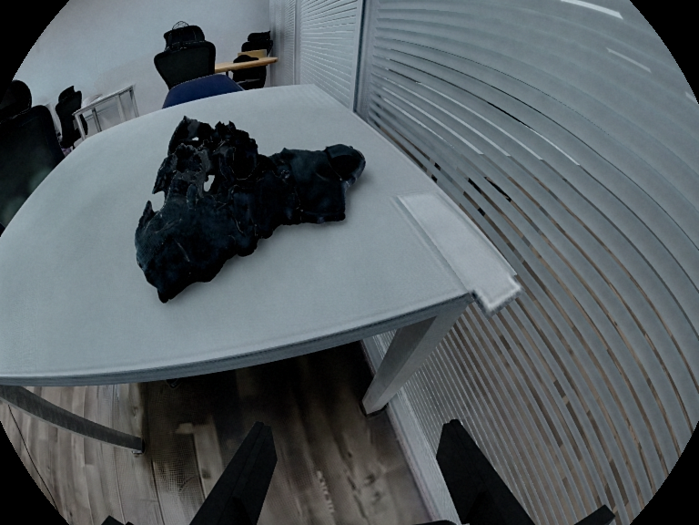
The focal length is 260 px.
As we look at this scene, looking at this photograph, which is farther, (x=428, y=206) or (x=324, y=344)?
(x=428, y=206)

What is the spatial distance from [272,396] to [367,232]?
0.782 metres

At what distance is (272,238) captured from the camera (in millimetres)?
262

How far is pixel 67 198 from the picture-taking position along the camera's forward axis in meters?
0.315

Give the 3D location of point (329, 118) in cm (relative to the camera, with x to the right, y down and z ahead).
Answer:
(-4.4, -32.6, 53.9)

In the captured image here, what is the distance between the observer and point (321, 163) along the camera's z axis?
0.297m

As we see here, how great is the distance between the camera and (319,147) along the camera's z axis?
16.61 inches

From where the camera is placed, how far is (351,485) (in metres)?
0.624

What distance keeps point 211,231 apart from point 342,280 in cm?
12.5

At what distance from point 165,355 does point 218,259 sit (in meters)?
0.101

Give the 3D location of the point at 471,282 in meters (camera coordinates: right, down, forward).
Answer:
(0.118, 0.019, 0.239)

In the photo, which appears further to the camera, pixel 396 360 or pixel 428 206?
pixel 396 360

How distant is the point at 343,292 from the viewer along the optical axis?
22.4 cm

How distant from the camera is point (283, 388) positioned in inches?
32.84

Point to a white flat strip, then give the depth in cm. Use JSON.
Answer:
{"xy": [469, 267], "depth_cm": 25.2}

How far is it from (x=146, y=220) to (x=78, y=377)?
0.170 meters

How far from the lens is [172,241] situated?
7.21 inches

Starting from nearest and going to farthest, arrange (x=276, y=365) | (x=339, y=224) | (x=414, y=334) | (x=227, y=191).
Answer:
(x=227, y=191) < (x=339, y=224) < (x=414, y=334) < (x=276, y=365)
